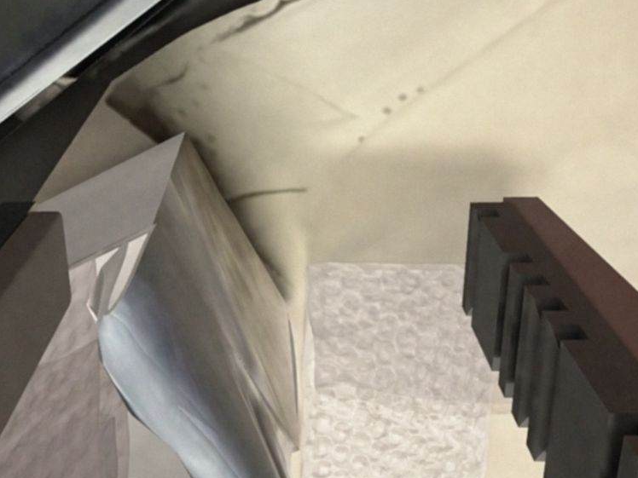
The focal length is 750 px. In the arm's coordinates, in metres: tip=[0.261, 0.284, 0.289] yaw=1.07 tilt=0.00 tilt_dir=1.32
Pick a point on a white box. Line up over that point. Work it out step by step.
White box: pixel (142, 227)
Going straight down, the gripper lands at: (274, 3)
Error right in the picture ~ -0.042 m
Error up in the picture ~ -0.058 m
Picture right, in the arm's axes = (cos(yaw), sin(yaw)) = (cos(1.07), sin(1.07)) = (0.480, 0.877)
Picture up, in the arm's axes = (-sin(yaw), cos(yaw)) = (-0.877, 0.480)
Move = error right * picture right + error up * picture up = -0.042 * (0.480, 0.877) + (-0.058) * (-0.877, 0.480) = (0.031, -0.065) m
New position = tip + move = (0.261, 0.284) + (0.031, -0.065) = (0.292, 0.219) m
Length of the move = sqrt(0.031**2 + (-0.065)**2) = 0.072 m
Lined up before moving (within 0.02 m)? 0.072 >= 0.02, so no
